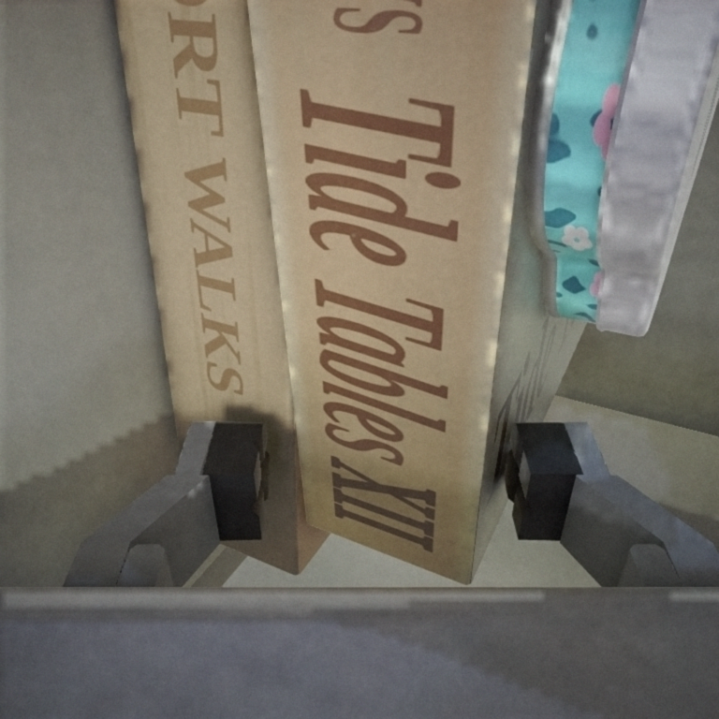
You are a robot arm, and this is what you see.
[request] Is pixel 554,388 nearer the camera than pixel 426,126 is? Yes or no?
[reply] No.
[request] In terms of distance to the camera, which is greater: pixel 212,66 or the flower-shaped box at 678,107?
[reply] Pixel 212,66.
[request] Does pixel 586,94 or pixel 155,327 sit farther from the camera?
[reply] Pixel 155,327.
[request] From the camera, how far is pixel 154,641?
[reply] 8.7 cm.
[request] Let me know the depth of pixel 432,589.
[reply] 9.6 cm.
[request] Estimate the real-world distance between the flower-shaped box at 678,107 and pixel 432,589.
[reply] 6.8 cm.
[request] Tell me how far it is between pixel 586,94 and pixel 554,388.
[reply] 11.4 cm.
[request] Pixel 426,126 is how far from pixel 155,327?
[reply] 7.9 cm.
